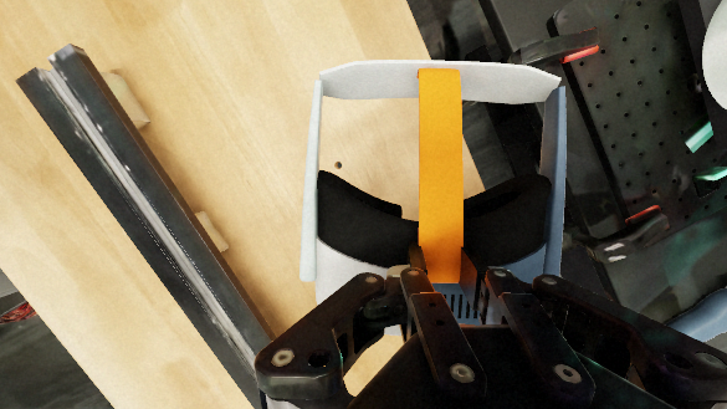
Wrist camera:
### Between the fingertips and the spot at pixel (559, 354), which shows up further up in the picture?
the fingertips

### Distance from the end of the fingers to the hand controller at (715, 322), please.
449 millimeters

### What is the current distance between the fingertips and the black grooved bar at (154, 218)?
315 millimeters

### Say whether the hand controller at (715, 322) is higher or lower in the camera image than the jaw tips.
lower

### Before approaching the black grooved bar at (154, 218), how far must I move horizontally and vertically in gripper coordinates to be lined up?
281 millimeters left, then 19 millimeters down

